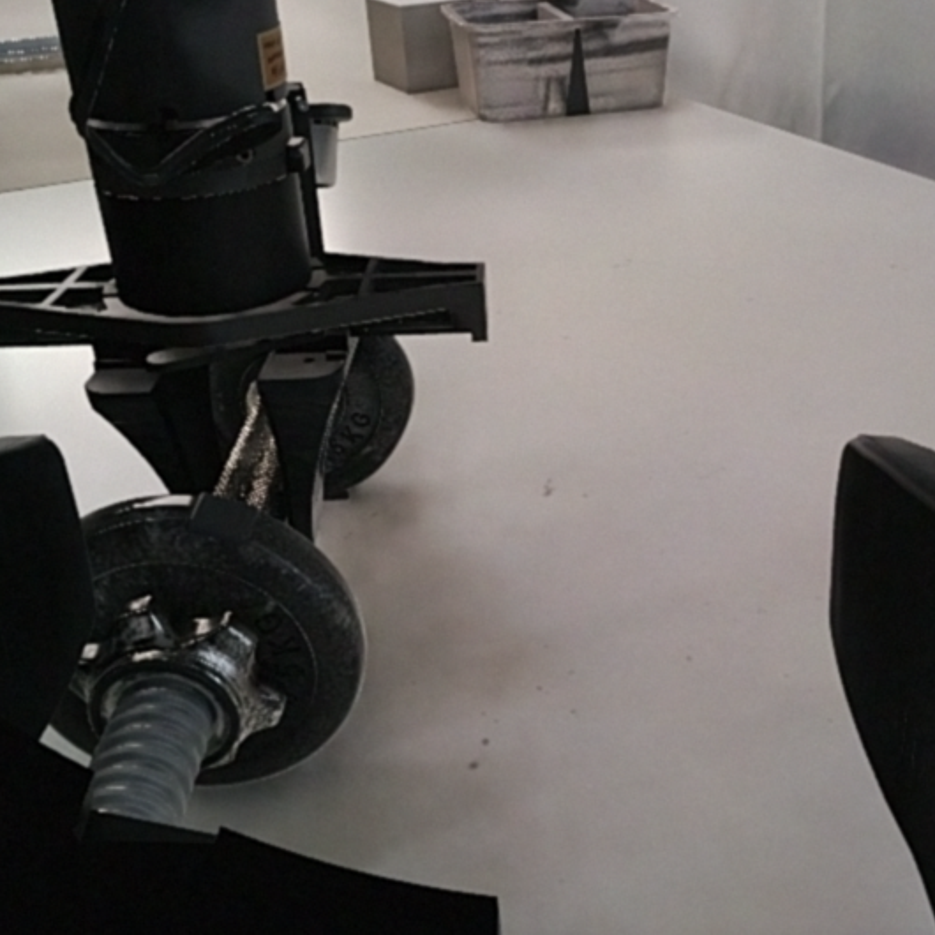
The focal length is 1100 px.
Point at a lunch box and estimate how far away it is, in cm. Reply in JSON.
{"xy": [510, 46], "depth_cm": 96.5}
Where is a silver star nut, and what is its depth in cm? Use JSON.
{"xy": [97, 674], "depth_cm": 27.7}
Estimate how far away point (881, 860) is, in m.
0.294
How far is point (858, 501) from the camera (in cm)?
9.8
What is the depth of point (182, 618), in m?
0.283
